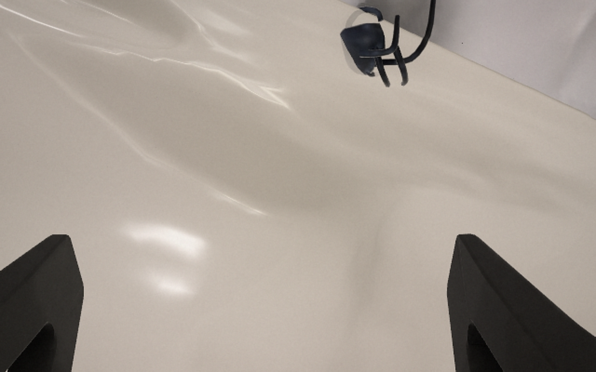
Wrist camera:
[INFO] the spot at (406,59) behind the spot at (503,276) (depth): 139 millimeters
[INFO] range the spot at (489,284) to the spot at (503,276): 3 millimeters
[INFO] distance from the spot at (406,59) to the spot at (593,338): 167 millimeters
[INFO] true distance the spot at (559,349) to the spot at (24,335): 70 millimeters
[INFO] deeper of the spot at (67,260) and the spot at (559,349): the spot at (67,260)
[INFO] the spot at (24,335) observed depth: 96 millimeters
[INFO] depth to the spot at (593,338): 80 millimeters
